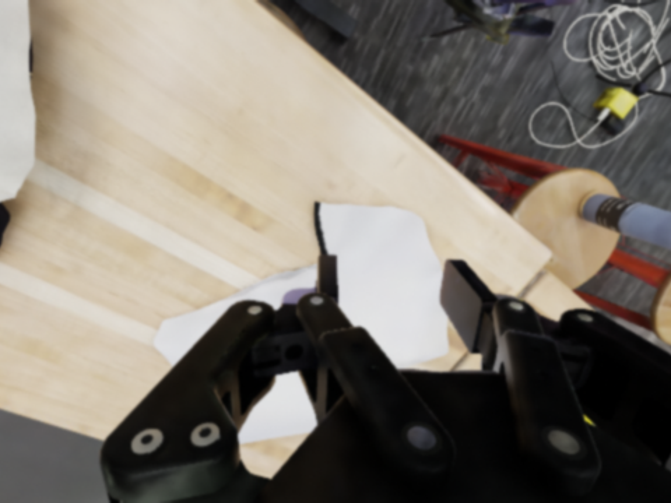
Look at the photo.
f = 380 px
How far is the point at x=304, y=299 from the blue flask @ x=605, y=206 in inches? Leave out the unit.
39.0
Tell which is farther away: the point at x=24, y=400 or the blue flask @ x=605, y=206.
blue flask @ x=605, y=206
Where along the depth axis is the point at x=352, y=275, counting from the camera in inches? Leave out the unit.
20.5
I'd like the distance from the camera to the point at x=551, y=91. [inches] Leave out the unit.
60.7
How far is the point at x=304, y=299 from where the picture was taken in inches? Leave out the unit.
4.6
Estimate the camera's range to the point at x=13, y=143. [inches] Leave out the unit.
11.6
Tell me how far into the scene the point at x=42, y=277 sits, measured from the camera. [inches] Leave out the unit.
17.4
